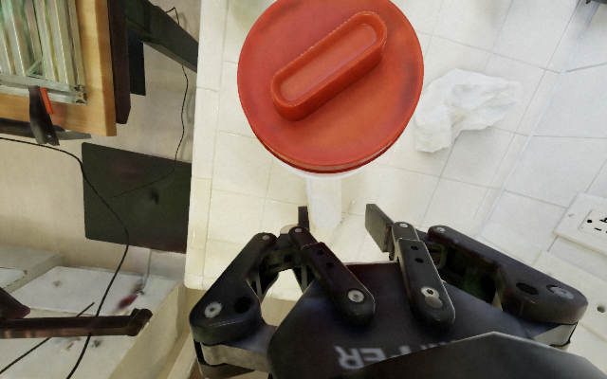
the white crumpled paper at pixel (468, 110) vs the red jug lid at pixel (342, 91) nearer:
the red jug lid
deeper object, pixel (303, 257) vs pixel (261, 367):
pixel (303, 257)
camera depth of pixel (228, 182):
39.4 cm
